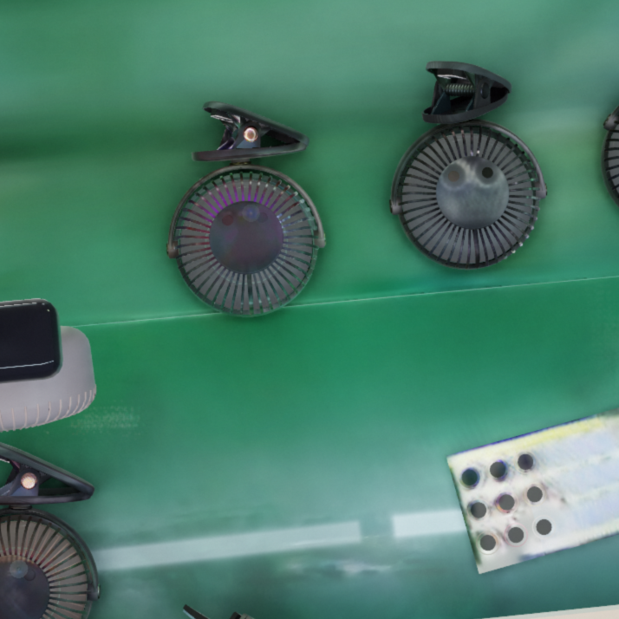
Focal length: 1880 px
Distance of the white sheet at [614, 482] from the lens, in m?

1.94

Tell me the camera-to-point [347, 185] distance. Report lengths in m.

1.97

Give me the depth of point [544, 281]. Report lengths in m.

1.97

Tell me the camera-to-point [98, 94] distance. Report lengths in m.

1.97

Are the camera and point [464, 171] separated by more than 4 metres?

no

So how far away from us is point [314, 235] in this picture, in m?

1.93

